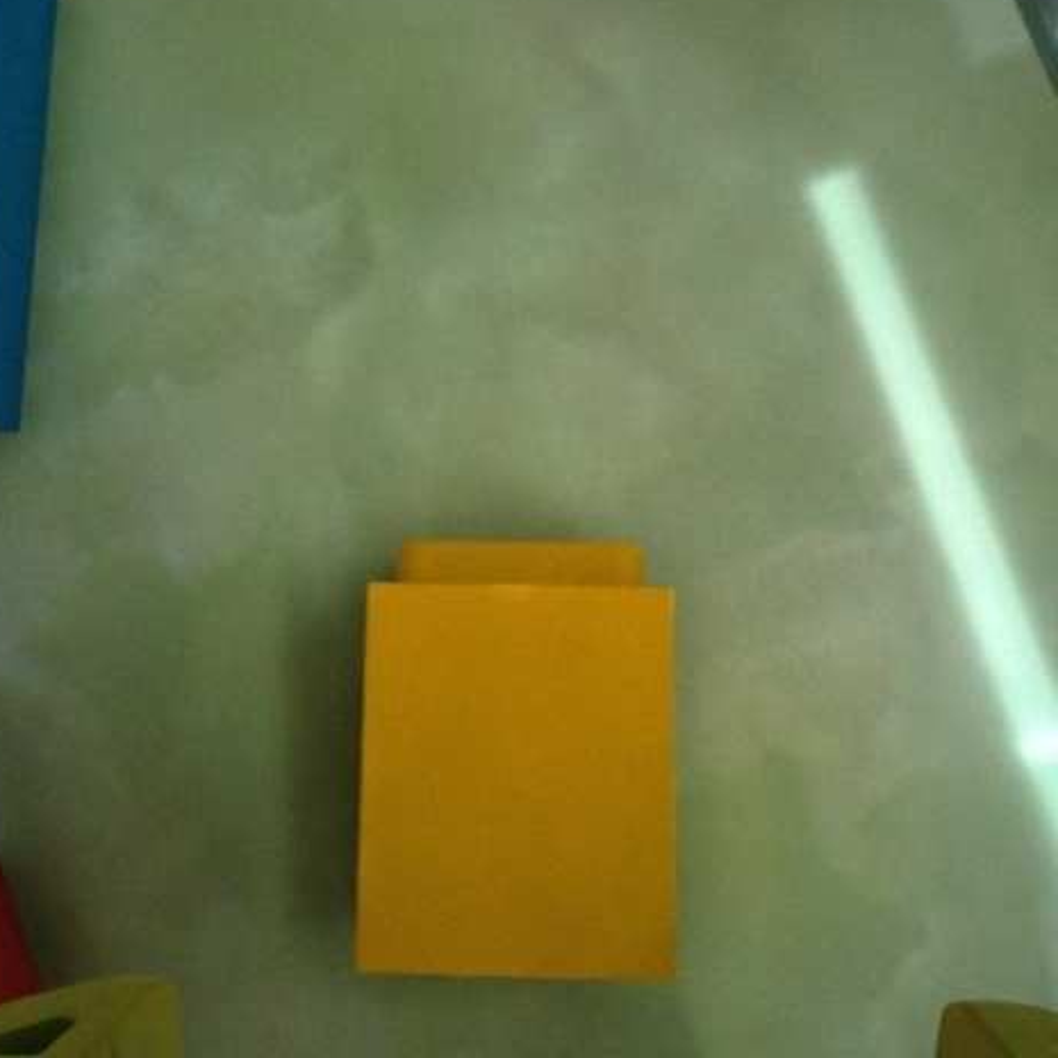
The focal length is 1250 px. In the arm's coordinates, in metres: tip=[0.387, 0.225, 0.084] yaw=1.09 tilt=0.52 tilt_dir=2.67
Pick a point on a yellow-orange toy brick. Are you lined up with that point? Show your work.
Yellow-orange toy brick: pixel (556, 720)
Spot straight below the gripper: (552, 950)
Offset right in the picture ~ 0.000 m
Offset up in the picture ~ 0.022 m
Picture right, in the arm's axes = (cos(yaw), sin(yaw)) = (cos(1.09), sin(1.09)) = (0.462, 0.887)
Picture up, in the arm's axes = (-sin(yaw), cos(yaw)) = (-0.887, 0.462)
Move = offset right * picture right + offset up * picture up = 0.000 * (0.462, 0.887) + 0.022 * (-0.887, 0.462) = (-0.020, 0.010) m
Target = tip + move = (0.387, 0.225) + (-0.020, 0.010) = (0.367, 0.235) m
Distance to move = sqrt((-0.020)**2 + 0.010**2) = 0.022 m
Lined up (within 0.02 m)? 0.022 >= 0.02, so no
